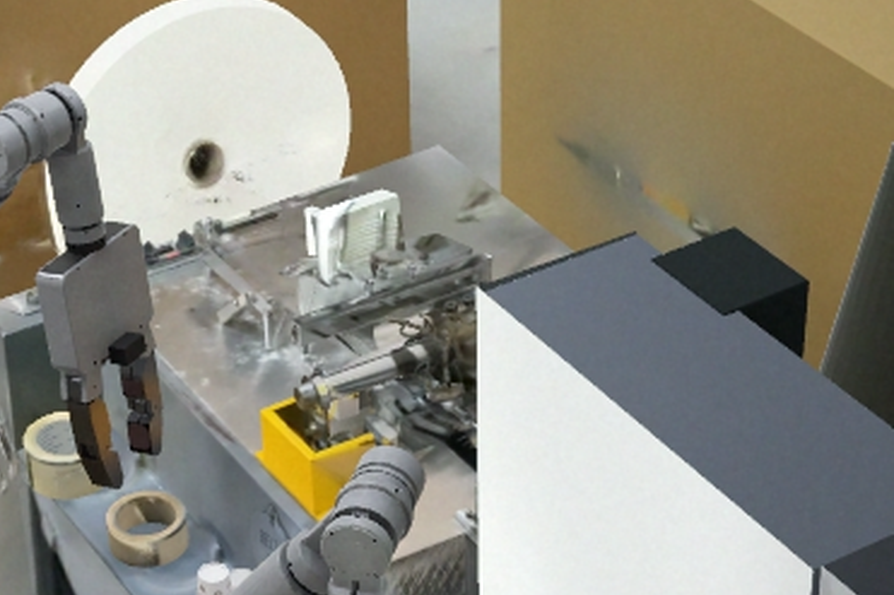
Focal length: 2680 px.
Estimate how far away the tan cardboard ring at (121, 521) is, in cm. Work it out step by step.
Physical span ~ 9.9 cm
Opposite edges: (108, 529), (187, 529)
Span in the image = 187 - 108 = 79 px
Depth = focal length * physical span / span in the image = 2680 * 9.9 / 79 = 335.8 cm
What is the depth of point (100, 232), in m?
3.010
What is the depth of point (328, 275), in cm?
336.4
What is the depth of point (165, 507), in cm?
337.7
